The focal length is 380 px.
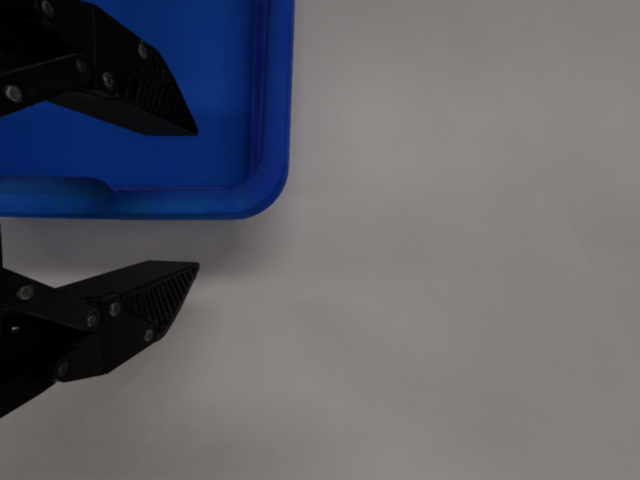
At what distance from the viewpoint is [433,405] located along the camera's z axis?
24.8 centimetres

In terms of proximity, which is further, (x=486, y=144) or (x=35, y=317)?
(x=486, y=144)

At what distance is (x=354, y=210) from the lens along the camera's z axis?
0.834 feet

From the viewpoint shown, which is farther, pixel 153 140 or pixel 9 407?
pixel 153 140

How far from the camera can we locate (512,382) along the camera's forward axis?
0.829ft

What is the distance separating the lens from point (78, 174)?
24.1cm

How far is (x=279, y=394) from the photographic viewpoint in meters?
0.24

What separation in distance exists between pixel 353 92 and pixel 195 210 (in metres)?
0.15

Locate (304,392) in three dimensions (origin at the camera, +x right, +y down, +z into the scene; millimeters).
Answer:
(-10, 97, 243)

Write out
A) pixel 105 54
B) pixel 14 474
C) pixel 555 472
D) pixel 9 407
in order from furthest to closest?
pixel 555 472
pixel 14 474
pixel 105 54
pixel 9 407

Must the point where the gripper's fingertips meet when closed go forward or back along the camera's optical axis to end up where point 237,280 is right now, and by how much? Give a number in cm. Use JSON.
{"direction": "forward", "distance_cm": 5.5}

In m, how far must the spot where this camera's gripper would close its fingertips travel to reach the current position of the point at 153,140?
0.08

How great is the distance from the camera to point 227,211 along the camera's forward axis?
170mm

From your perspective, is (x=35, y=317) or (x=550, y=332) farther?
(x=550, y=332)

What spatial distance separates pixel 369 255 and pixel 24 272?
21.8cm

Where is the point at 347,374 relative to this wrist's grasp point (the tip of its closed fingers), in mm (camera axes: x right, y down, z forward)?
(88, 107, 55)

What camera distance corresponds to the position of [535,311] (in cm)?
25.7

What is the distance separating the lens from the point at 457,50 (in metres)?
0.27

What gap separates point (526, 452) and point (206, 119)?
0.30 metres

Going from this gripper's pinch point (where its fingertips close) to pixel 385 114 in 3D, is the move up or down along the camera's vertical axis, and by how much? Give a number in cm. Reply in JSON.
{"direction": "up", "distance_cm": 6.6}

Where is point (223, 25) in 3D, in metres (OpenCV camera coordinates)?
(-0.065, -0.144, 0.255)

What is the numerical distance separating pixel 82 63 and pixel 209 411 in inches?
8.08

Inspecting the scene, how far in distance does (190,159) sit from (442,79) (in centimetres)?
18.0

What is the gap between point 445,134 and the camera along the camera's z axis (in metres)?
0.26

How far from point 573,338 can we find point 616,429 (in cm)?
6.6

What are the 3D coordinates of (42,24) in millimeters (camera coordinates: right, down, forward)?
(-69, -53, 94)

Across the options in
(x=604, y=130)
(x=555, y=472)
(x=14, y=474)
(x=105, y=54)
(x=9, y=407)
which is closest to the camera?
(x=9, y=407)
